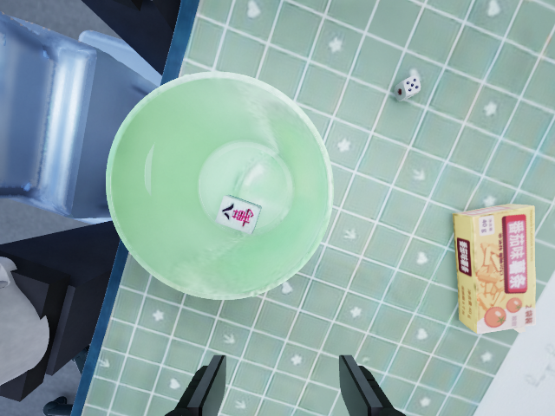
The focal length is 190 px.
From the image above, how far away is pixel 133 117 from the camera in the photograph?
0.394 feet

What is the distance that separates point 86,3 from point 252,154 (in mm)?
325

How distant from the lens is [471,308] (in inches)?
9.36

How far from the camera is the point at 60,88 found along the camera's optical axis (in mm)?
263

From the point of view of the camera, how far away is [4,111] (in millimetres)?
224

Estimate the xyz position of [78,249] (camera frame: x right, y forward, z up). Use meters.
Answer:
(-0.336, 0.326, -0.070)

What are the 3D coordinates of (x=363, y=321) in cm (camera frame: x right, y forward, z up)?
(11.6, 25.9, -15.3)

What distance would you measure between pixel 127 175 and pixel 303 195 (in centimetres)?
14.4

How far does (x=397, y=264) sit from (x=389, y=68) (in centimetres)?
23.7

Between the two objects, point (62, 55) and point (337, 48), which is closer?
point (337, 48)

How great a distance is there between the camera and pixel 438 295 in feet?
0.835

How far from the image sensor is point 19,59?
0.733 feet

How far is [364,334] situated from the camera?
0.261 m

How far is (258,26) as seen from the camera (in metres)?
0.216

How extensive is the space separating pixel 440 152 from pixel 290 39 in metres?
0.221

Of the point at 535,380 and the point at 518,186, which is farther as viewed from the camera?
the point at 535,380
